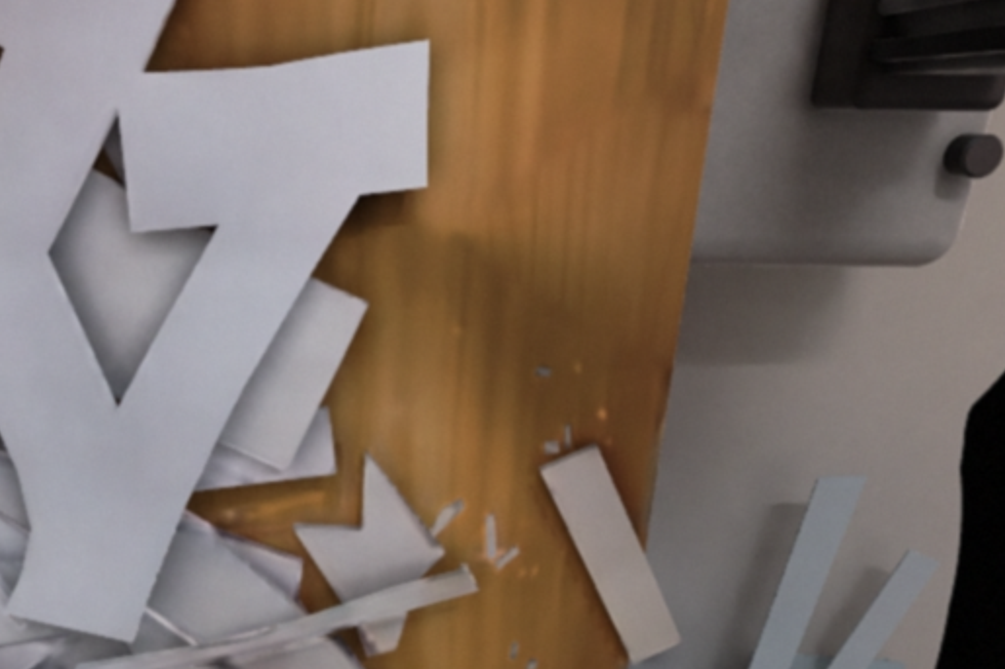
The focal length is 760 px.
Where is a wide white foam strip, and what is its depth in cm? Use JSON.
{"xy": [627, 584], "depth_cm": 26.9}
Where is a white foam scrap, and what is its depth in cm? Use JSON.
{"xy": [354, 566], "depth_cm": 26.8}
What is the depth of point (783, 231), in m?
0.761
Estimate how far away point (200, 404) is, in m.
0.231
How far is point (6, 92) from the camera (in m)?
0.205
